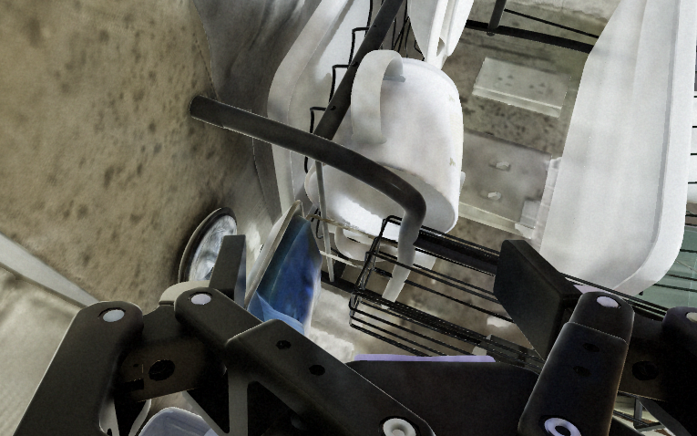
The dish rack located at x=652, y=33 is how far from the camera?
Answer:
Roughly 15 in from the viewpoint.
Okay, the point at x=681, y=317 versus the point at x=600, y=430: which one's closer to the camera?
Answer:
I'd say the point at x=600, y=430.
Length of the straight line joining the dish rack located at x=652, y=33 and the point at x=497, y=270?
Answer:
Roughly 12 in.
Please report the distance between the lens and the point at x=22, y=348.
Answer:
I'd estimate 14 in.
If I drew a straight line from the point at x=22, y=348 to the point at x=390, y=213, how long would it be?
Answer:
About 12 in apart.
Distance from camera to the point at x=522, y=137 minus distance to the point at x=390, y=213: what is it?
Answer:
9 in, approximately.
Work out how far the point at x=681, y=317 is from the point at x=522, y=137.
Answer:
That's roughly 21 in.
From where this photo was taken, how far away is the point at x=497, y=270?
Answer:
Looks like 7 in.
